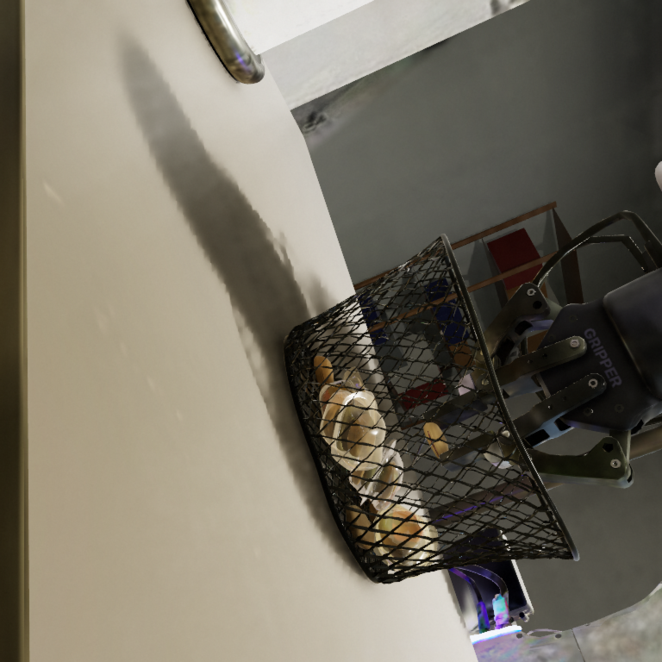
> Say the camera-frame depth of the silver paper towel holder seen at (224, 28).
about 614 mm
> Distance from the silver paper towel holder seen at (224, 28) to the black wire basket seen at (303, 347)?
about 321 mm
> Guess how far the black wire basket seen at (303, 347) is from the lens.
about 425 mm
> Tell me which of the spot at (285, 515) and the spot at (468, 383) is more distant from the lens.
the spot at (468, 383)
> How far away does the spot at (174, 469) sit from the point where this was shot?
about 236 mm
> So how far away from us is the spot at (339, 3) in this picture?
about 648 mm
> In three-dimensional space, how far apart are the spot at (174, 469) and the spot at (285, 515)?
about 100 mm
